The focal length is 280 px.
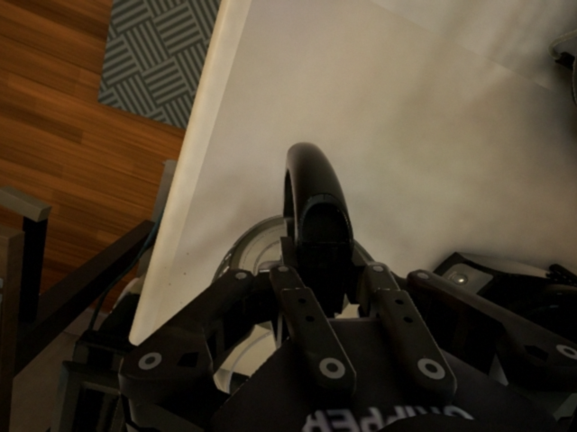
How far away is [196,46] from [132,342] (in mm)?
1053

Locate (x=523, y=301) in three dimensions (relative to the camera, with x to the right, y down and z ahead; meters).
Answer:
(0.225, 0.082, 0.270)

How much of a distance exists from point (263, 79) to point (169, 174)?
2.907 feet

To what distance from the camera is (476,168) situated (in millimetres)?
284

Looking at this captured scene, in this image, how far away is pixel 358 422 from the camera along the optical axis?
0.202 feet

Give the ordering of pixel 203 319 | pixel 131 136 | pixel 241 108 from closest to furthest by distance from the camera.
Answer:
pixel 203 319 < pixel 241 108 < pixel 131 136

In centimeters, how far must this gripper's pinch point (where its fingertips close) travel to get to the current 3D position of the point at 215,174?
15.0

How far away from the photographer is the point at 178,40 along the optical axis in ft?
3.311

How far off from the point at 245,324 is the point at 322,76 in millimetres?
224

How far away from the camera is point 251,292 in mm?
113

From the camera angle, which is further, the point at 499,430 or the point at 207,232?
the point at 207,232

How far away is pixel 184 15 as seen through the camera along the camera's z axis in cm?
98.7

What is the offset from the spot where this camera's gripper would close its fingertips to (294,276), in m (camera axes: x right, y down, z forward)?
(-0.012, 0.003, -0.054)

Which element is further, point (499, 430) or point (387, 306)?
point (387, 306)

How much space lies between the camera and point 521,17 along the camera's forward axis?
24.4cm

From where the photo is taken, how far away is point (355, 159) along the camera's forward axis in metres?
0.275

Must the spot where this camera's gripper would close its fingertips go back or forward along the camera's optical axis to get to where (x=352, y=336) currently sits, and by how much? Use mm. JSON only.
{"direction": "back", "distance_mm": 82}

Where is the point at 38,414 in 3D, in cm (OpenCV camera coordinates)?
(-83.6, 66.3, 91.0)

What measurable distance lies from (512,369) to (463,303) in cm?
2.5

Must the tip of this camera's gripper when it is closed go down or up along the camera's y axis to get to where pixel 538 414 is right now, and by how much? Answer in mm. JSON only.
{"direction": "down", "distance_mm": 26}

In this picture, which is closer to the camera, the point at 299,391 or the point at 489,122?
the point at 299,391

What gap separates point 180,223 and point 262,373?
0.791 ft

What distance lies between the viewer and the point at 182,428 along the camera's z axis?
0.067m

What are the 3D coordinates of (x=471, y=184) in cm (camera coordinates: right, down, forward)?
(18.8, -3.3, 28.8)

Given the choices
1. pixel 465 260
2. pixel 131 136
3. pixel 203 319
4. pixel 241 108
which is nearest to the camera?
pixel 203 319

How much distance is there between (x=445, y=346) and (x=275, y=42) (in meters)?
0.252

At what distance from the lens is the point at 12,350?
0.411m
